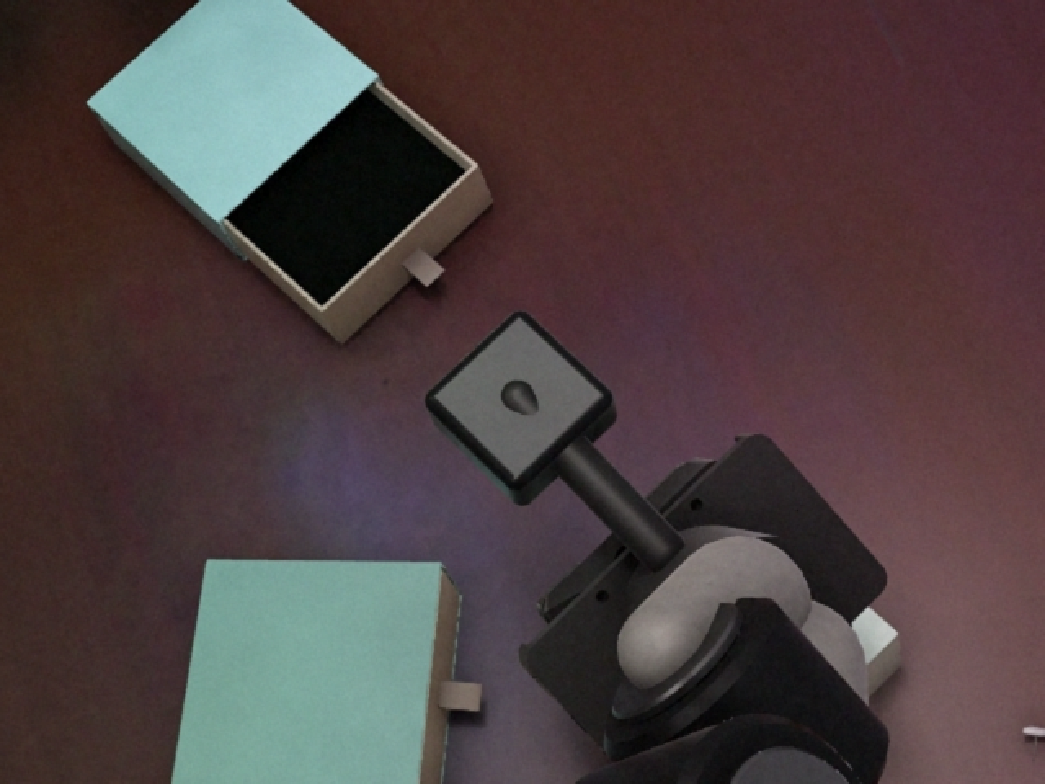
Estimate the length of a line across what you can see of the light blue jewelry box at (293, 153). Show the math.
Real span ≈ 9.5 cm
Endpoints: (218, 238), (370, 69)
Apparent span = √((370 − 218)² + (238 − 69)²) = 227 px
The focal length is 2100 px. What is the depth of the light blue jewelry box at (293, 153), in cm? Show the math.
Depth = focal length × real span ÷ apparent span = 2100 × 9.5 ÷ 227 = 87.9 cm
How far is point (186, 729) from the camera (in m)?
0.773
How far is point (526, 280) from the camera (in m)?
0.865
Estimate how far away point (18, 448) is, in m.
0.880
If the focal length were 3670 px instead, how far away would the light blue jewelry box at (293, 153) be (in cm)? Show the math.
Depth = focal length × real span ÷ apparent span = 3670 × 9.5 ÷ 227 = 153.6 cm
